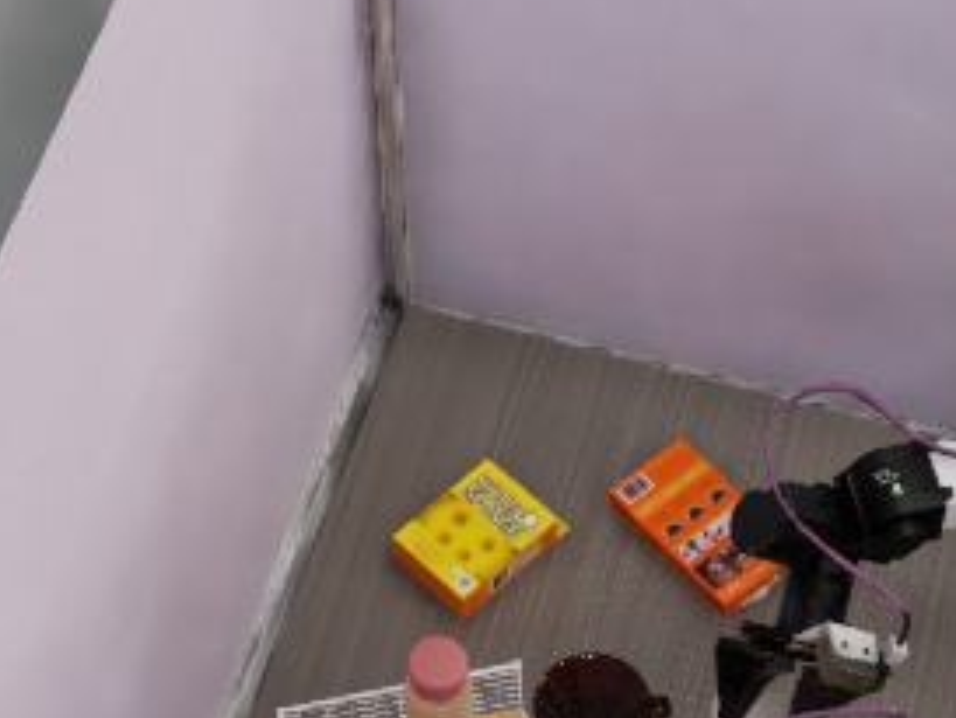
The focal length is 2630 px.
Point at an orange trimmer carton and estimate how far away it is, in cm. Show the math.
Pixel: (670, 488)
Edge pixels: (641, 467), (766, 588)
Apparent size = sqrt((766 - 641)^2 + (588 - 467)^2) = 174 px
Real size ≈ 18.2 cm
Depth = focal length * real size / apparent size = 2630 * 18.2 / 174 = 275.1 cm
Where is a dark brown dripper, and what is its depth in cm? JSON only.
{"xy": [621, 716], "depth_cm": 238.8}
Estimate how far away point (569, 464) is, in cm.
271.9
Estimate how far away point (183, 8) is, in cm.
195.5
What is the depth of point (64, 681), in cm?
207.3
